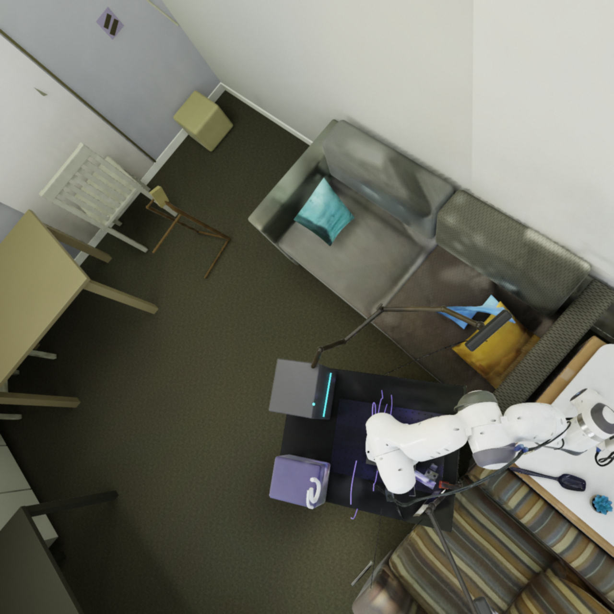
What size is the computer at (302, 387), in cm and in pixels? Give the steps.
Physical size ≈ 21.1 cm
Endpoints: (299, 416), (306, 362)
Apparent size = √((306 − 299)² + (416 − 362)²) = 54 px
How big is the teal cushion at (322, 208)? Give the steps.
Physical size ≈ 23.8 cm
Endpoints: (309, 198), (345, 225)
Apparent size = √((345 − 309)² + (225 − 198)²) = 45 px
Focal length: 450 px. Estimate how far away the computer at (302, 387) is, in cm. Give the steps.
Depth = focal length × physical size / apparent size = 450 × 21.1 / 54 = 175.8 cm
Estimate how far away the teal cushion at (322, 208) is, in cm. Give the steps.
Depth = focal length × physical size / apparent size = 450 × 23.8 / 45 = 238.0 cm
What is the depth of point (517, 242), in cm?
187.5
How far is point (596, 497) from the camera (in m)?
1.55
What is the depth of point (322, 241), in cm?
249.2
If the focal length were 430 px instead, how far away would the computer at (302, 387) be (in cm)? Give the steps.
Depth = focal length × physical size / apparent size = 430 × 21.1 / 54 = 168.0 cm
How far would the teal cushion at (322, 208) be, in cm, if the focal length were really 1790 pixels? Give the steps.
Depth = focal length × physical size / apparent size = 1790 × 23.8 / 45 = 946.7 cm
